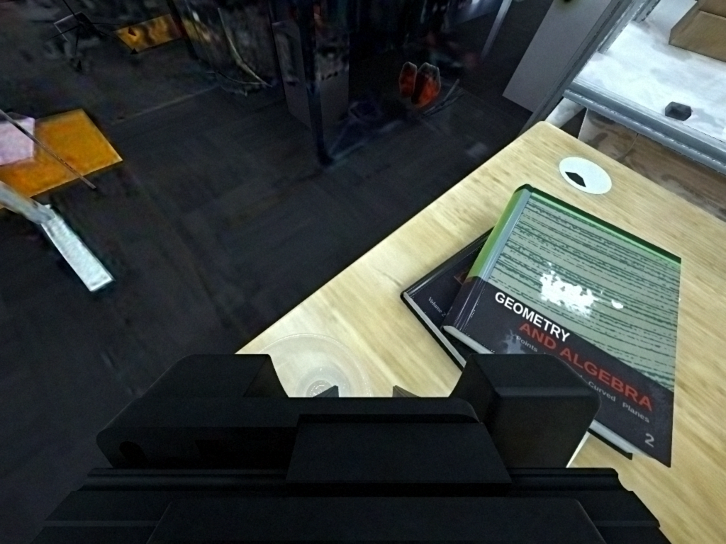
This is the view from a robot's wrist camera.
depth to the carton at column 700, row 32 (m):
0.718
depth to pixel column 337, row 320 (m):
0.280
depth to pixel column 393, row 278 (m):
0.309
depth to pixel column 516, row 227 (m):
0.281
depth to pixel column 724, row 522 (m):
0.223
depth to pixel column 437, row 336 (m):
0.276
